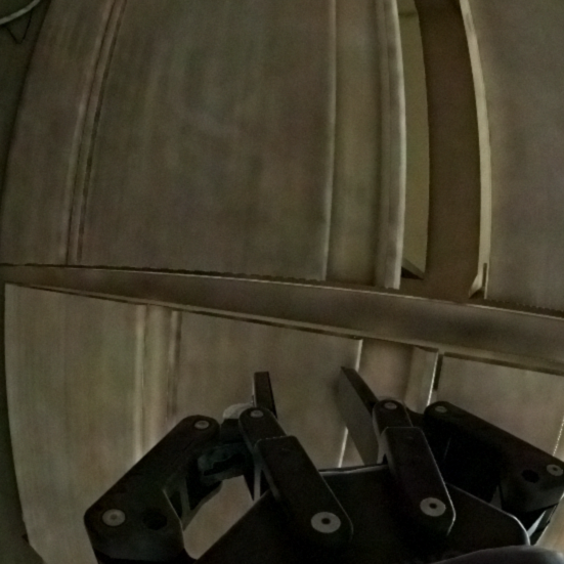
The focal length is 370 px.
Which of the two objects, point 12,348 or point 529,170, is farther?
point 12,348

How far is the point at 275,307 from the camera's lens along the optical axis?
20.4 cm

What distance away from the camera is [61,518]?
11.97 inches

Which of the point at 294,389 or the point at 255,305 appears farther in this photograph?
the point at 255,305

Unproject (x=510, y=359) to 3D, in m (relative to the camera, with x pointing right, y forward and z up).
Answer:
(0.128, 0.178, -0.039)

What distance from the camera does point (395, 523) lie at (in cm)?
7.1

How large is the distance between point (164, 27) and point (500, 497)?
367mm

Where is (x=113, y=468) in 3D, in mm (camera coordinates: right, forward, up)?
(-137, 256, -151)

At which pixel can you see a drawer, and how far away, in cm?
[197,139], 23.4 cm

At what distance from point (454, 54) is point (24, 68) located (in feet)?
2.435

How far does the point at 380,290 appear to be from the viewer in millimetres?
661

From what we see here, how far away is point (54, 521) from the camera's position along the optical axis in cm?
31.3

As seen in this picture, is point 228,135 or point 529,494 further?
point 228,135

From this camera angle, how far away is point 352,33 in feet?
0.658

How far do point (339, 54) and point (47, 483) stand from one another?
1.594ft

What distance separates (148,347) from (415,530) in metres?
0.232

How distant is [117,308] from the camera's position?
0.256m

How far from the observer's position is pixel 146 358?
0.848 ft
